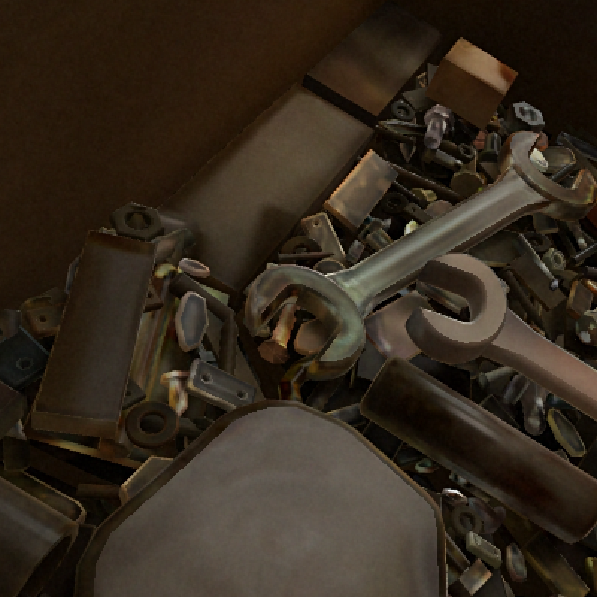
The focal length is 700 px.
Hey, how wide's the dark brown block at column 114, row 297 (centimetres)? Just the number. 1.2
What's the distance to the small bolt at column 439, row 123 from the camera position (centimetres)? Just the number. 20.1
Distance from camera: which is greater, the double ended wrench or the dark brown block at column 114, row 297? double ended wrench
